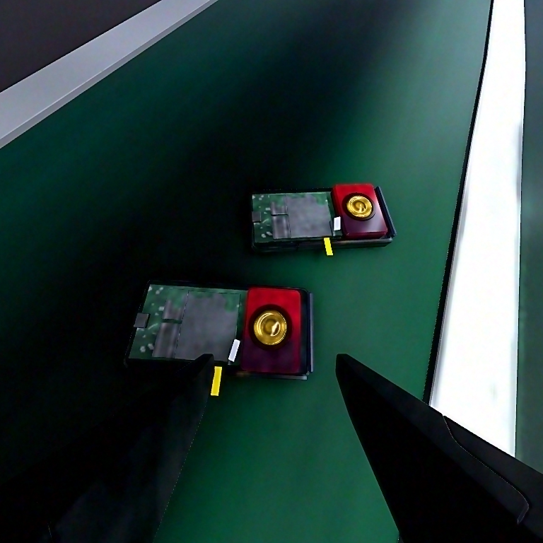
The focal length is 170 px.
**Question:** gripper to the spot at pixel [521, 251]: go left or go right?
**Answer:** Right.

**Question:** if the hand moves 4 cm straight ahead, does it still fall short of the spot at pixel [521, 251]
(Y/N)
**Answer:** Y.

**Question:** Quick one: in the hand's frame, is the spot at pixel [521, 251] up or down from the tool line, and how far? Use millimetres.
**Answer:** Up: 47 mm.

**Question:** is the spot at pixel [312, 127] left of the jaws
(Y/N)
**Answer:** N.

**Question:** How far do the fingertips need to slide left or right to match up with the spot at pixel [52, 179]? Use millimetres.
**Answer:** Left: 195 mm.

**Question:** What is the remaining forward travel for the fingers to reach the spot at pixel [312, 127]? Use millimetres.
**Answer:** 140 mm.

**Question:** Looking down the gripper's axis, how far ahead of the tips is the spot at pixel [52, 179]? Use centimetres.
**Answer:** 9.3 cm.

